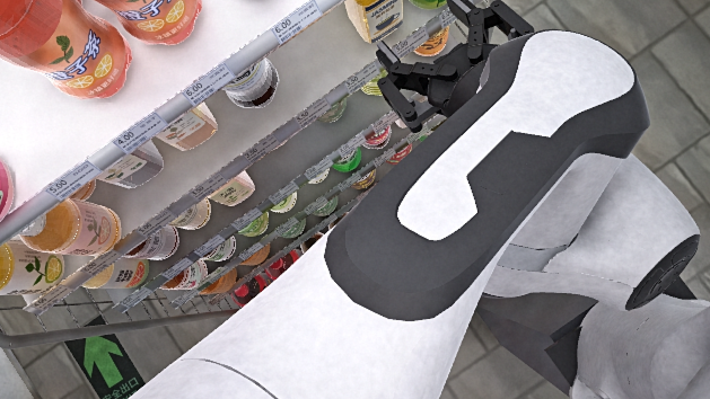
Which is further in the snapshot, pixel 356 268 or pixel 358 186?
pixel 358 186

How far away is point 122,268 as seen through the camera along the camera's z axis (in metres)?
1.03

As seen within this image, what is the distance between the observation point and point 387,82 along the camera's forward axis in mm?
651

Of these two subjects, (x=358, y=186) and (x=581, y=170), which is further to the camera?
(x=358, y=186)

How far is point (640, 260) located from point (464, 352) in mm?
1662

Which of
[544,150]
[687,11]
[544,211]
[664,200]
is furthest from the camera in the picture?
[687,11]

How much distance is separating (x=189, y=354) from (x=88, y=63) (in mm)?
368

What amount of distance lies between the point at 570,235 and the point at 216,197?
0.66 metres

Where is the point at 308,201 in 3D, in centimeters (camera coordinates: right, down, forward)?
(-9.0, 0.3, 138.2)

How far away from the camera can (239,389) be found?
263 millimetres

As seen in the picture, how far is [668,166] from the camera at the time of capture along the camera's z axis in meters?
2.08

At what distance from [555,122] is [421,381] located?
15.7cm

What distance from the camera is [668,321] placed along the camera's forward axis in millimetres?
623

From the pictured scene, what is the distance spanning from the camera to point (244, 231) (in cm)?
126.1

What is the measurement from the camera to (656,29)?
212.3cm

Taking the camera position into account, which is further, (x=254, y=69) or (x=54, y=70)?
(x=254, y=69)

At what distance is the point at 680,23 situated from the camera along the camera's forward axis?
2.12 m

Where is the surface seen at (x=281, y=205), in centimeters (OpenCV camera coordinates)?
(-13.4, 1.1, 129.4)

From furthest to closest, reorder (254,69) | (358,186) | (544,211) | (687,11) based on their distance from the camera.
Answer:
(687,11), (358,186), (254,69), (544,211)

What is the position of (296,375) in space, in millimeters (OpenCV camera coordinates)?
(-22, 67, 272)

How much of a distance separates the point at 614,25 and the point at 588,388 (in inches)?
63.20

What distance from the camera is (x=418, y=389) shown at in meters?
0.29

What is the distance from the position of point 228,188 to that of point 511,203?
73.6cm
